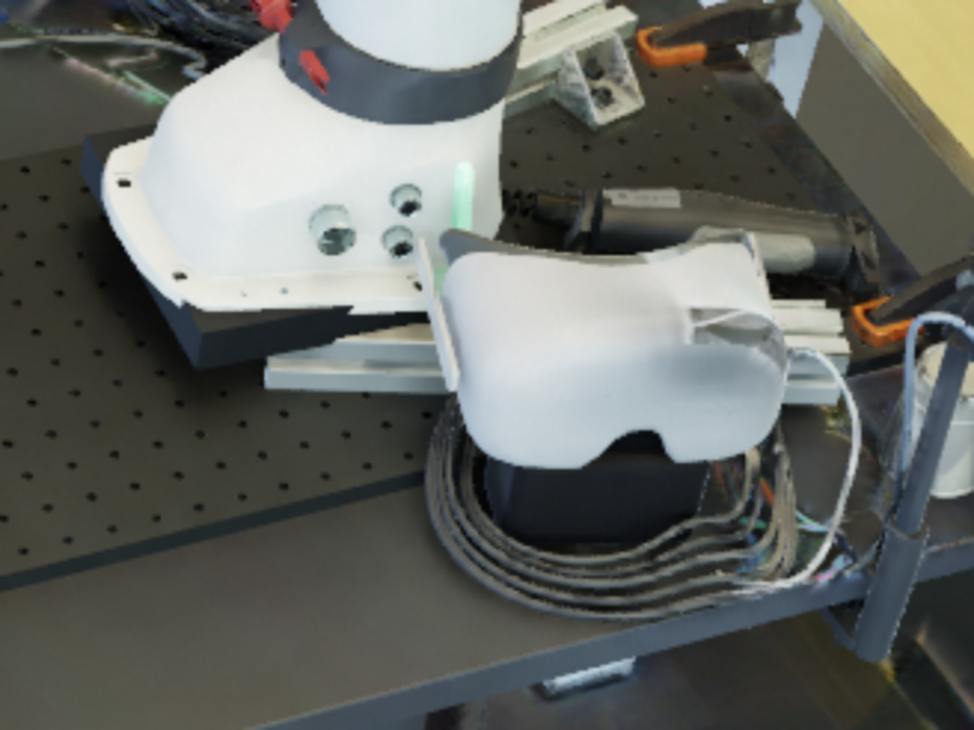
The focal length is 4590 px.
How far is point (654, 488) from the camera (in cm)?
249.7
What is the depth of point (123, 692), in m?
2.364
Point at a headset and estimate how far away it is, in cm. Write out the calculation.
Position in the image: (583, 387)
Edges: (445, 387), (783, 387)
Size in pixels = 783 − 445 = 338 px
Actual size ≈ 18.1 cm
Depth = focal length × actual size / size in pixels = 4590 × 18.1 / 338 = 245.8 cm
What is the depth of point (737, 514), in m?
2.533
